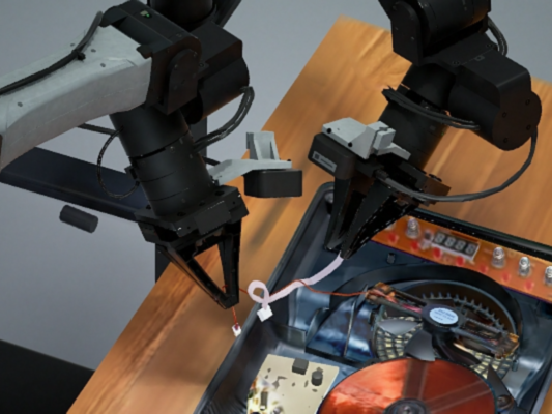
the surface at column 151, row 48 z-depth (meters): 2.09
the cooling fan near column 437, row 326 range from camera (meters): 2.29
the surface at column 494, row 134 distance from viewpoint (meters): 2.20
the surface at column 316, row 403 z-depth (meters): 2.26
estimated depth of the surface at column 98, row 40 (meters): 2.09
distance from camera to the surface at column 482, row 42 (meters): 2.24
